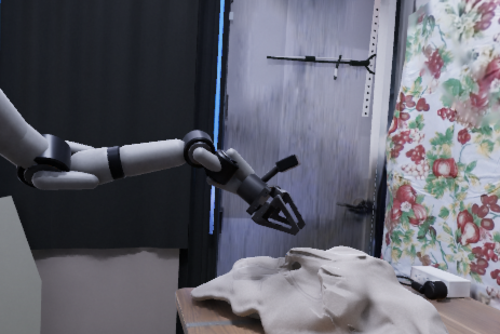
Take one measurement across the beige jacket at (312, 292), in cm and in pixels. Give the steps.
True size: about 43.1 cm
Opposite edges: (218, 276), (439, 315)
Apparent size = sqrt((439 - 218)^2 + (315 - 276)^2) = 224 px
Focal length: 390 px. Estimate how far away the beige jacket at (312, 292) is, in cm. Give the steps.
Depth = focal length * true size / apparent size = 390 * 43.1 / 224 = 75.0 cm
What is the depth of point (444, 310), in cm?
89.8
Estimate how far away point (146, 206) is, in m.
1.974
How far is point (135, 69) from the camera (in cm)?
190.6
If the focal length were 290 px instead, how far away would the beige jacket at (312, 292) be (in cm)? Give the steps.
Depth = focal length * true size / apparent size = 290 * 43.1 / 224 = 55.8 cm
